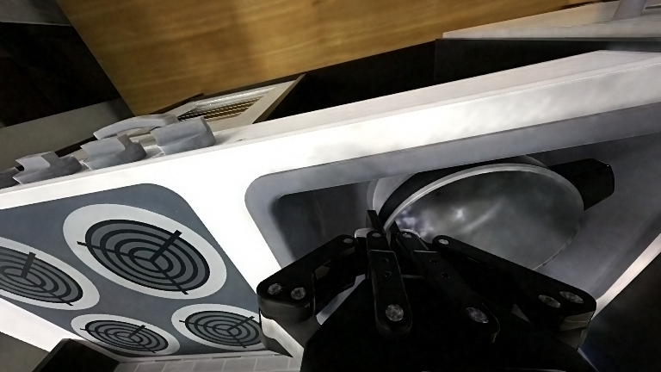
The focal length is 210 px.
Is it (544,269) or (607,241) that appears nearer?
(607,241)

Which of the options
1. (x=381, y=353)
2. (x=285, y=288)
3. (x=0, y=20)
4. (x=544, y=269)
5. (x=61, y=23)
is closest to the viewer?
(x=381, y=353)

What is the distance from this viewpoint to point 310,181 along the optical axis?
0.120m

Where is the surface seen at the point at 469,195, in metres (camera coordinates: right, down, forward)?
(0.124, 0.009, 0.191)

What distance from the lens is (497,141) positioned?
0.104m

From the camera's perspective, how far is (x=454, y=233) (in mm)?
215

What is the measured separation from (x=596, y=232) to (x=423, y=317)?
187 mm

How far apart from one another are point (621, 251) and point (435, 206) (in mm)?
119

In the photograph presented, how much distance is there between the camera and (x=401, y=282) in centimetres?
7.9

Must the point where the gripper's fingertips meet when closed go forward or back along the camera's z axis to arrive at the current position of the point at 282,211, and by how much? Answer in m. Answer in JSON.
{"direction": "back", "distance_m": 0.022}

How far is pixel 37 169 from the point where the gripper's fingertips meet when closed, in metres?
0.295

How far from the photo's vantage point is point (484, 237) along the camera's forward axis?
19.6 centimetres

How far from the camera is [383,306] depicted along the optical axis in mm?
68

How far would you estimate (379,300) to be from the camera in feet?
0.232

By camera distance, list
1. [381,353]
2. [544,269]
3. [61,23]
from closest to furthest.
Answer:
[381,353]
[544,269]
[61,23]

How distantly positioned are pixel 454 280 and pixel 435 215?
136 millimetres

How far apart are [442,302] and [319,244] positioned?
15.4cm

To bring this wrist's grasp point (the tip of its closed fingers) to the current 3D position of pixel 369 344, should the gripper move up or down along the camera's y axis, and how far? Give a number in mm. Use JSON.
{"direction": "down", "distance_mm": 18}

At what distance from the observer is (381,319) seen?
2.53 inches

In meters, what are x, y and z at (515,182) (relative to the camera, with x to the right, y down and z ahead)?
(0.149, -0.003, 0.173)

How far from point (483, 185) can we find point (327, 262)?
0.162 meters

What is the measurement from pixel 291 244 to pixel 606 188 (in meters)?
0.191

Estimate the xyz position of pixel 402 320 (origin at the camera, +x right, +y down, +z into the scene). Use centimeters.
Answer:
(2.2, 4.0, 6.4)

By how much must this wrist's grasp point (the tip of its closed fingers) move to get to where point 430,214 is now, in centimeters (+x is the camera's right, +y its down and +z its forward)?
(6.0, 0.0, 3.7)

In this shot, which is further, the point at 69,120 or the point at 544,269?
the point at 69,120

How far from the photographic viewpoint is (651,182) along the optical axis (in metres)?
0.124

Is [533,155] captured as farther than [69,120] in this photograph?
No
